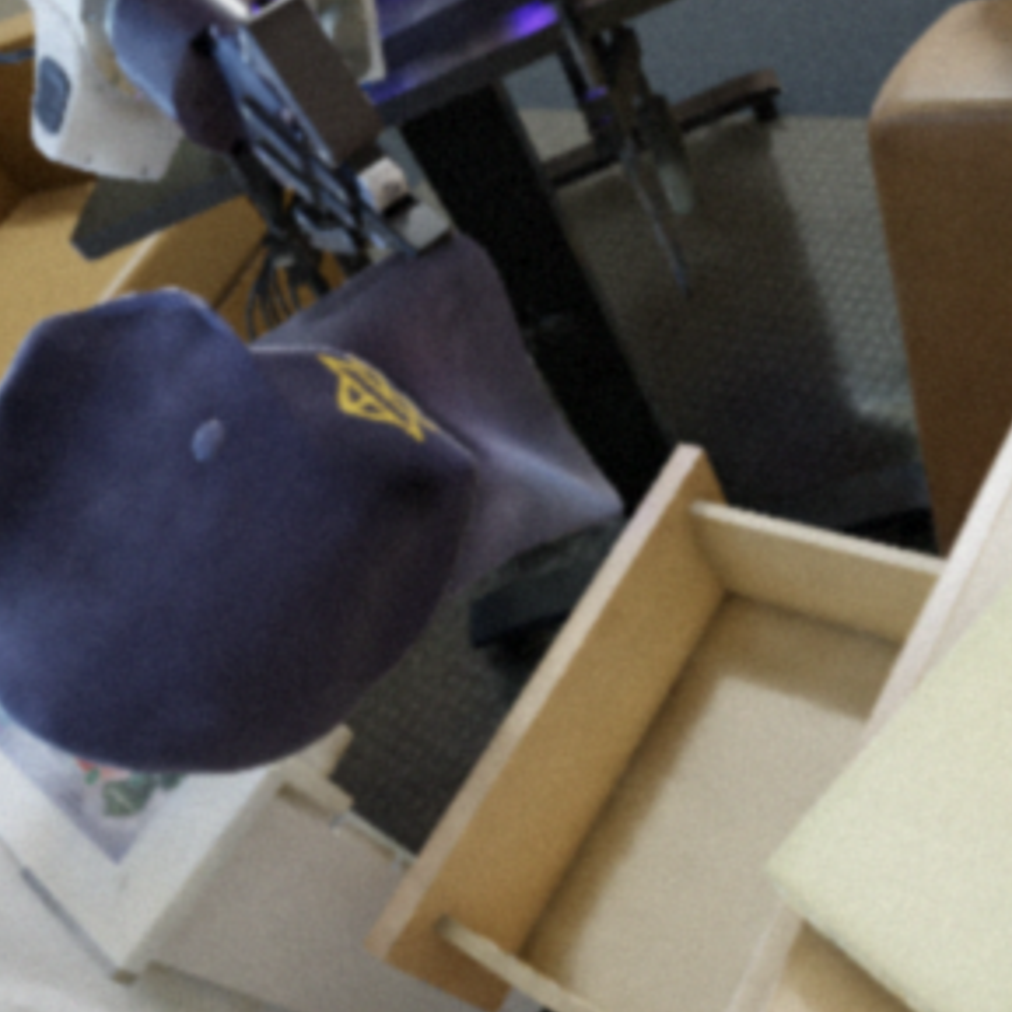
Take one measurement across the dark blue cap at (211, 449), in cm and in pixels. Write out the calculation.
Physical size ≈ 17.1 cm
Opposite edges: (127, 294), (353, 710)
Size in the image = √((353 - 127)² + (710 - 294)²) = 473 px
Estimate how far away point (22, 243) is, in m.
1.626
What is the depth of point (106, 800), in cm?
57.5
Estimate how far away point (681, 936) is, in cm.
61.9
